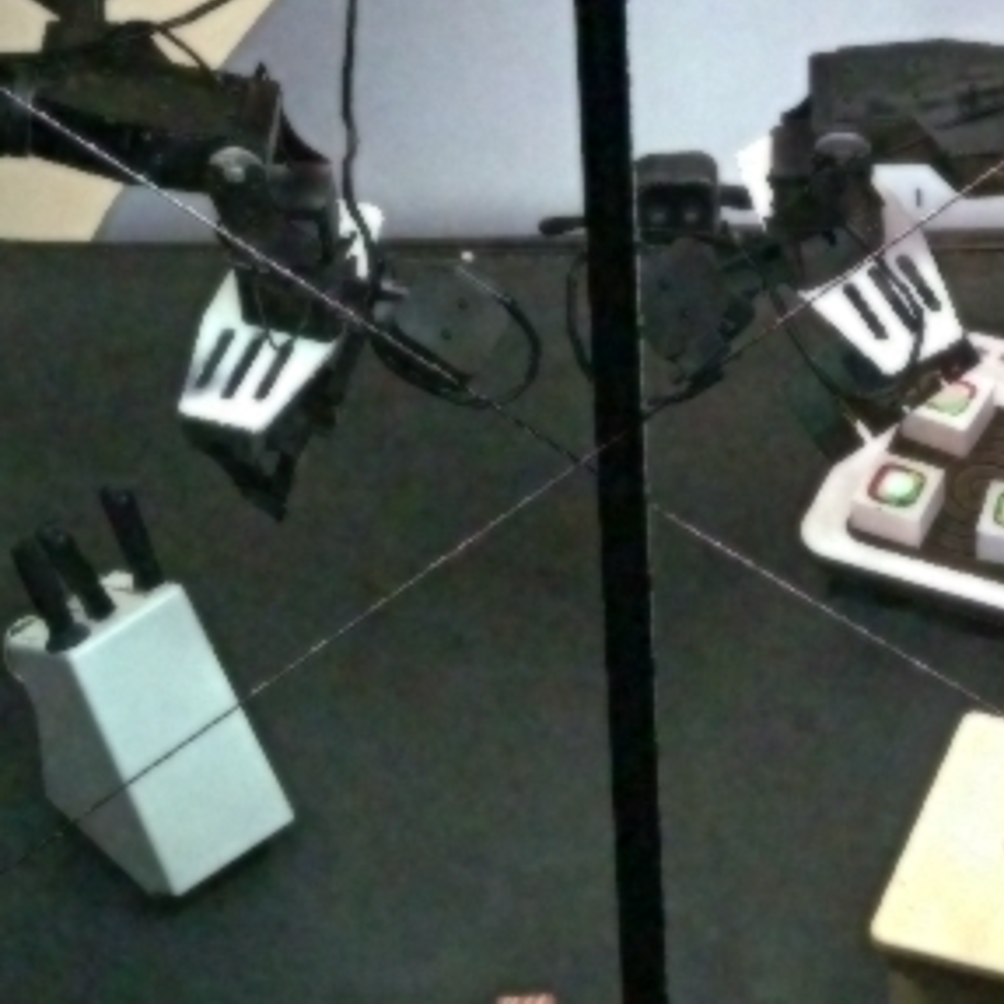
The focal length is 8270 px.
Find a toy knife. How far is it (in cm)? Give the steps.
Pixel: (113, 502)
Edge pixels: (129, 486), (133, 594)
Size in the image = √((133 − 129)² + (594 − 486)²) = 108 px
Real size ≈ 5.4 cm
Distance = focal length × real size ÷ size in the image = 8270 × 5.4 ÷ 108 = 413.5 cm
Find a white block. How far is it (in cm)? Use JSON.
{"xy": [1002, 536], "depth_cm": 412.6}
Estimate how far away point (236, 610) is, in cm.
415.9
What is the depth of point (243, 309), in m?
3.867
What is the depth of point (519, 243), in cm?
434.5
